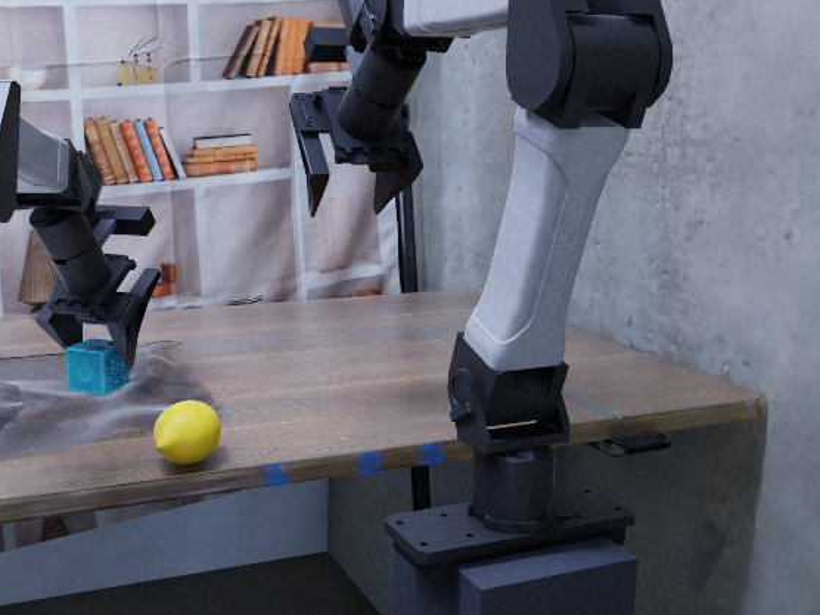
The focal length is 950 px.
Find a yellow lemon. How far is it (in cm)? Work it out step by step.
Position in the image: (176, 426)
Opposite edges: (163, 456), (211, 408)
Size in the image = sqrt((211 - 163)^2 + (456 - 408)^2) = 68 px
Real size ≈ 6.5 cm
Distance = focal length * real size / size in the image = 950 * 6.5 / 68 = 90.8 cm
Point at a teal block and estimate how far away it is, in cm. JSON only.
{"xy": [90, 375], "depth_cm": 113.3}
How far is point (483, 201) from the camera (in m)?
1.750
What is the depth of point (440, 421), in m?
1.054
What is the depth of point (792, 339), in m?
1.107
